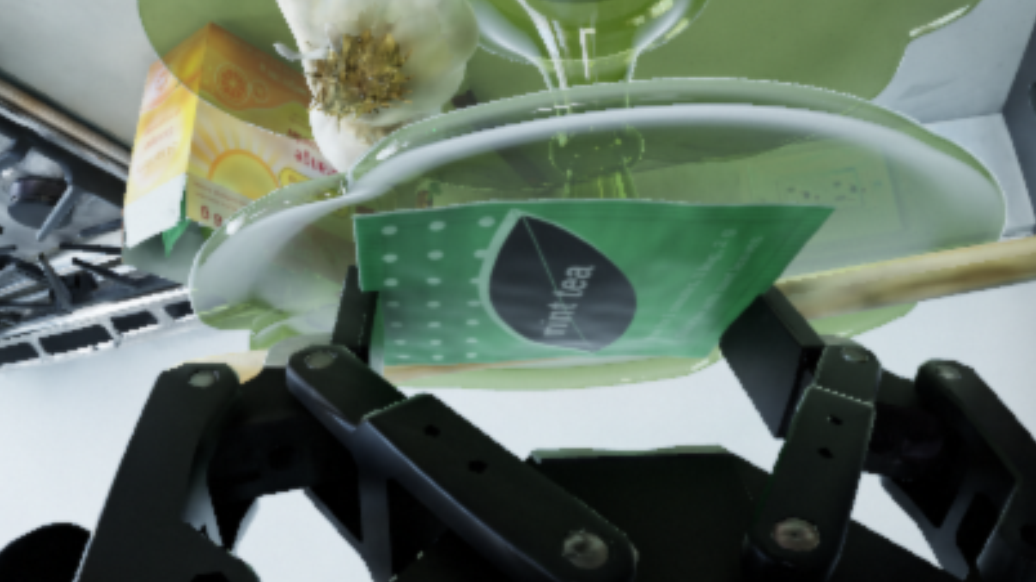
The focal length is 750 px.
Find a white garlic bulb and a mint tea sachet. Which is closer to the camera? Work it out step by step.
White garlic bulb: at (390, 57), depth ~ 17.9 cm
Mint tea sachet: at (527, 274), depth ~ 13.9 cm
Compare the depths: 13.9 < 17.9
Closer: mint tea sachet
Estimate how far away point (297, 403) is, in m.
0.118
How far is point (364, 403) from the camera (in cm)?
10.7
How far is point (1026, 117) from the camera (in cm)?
43.9
